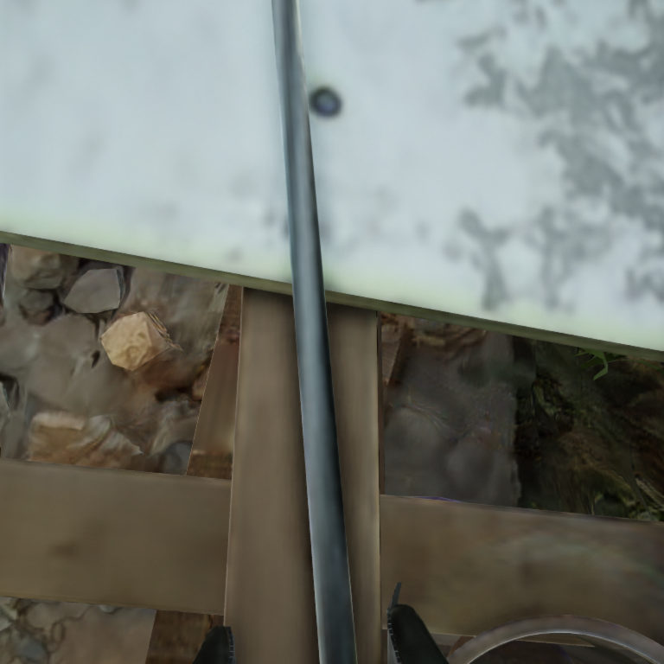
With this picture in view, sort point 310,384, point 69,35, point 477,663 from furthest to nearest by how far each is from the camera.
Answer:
point 477,663 > point 69,35 > point 310,384

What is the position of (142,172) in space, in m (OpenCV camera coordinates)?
(-0.043, -0.036, 0.129)

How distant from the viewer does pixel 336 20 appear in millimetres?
146

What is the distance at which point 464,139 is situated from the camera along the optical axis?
0.460 feet

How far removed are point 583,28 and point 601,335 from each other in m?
0.087

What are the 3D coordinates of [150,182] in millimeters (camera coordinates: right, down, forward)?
(-41, -34, 128)

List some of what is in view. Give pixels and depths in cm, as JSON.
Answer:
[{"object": "steel rod", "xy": [337, 610], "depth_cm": 10.4}]

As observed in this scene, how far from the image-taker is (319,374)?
11.5 cm

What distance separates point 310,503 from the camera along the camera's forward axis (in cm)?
11.0

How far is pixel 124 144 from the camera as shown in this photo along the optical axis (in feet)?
0.428

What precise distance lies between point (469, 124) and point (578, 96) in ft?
0.104

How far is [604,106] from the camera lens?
5.79 inches

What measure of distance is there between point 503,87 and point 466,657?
0.479ft

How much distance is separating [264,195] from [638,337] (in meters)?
0.092

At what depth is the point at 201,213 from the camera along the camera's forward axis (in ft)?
0.419

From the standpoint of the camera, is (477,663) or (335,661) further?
(477,663)

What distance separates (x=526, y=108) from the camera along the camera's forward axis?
14.5 cm

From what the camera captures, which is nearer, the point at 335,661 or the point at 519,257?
the point at 335,661
